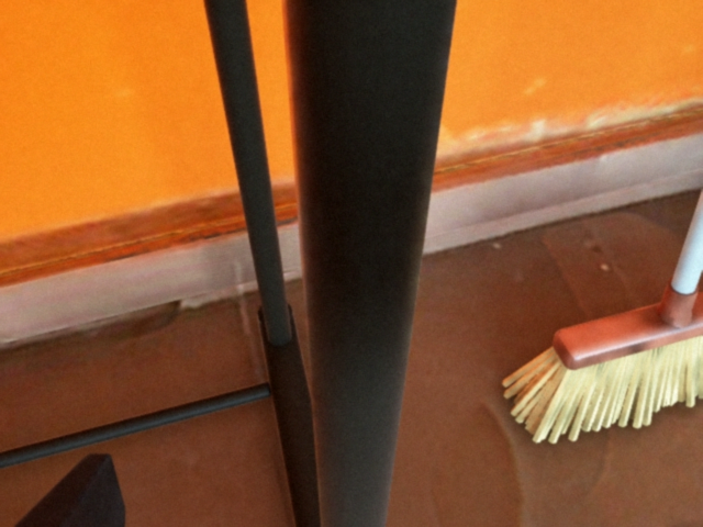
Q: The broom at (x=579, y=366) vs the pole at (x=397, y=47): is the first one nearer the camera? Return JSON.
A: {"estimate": false}
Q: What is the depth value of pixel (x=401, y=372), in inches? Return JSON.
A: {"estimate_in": 6.7}
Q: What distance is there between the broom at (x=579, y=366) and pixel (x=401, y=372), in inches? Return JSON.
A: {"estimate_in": 20.8}
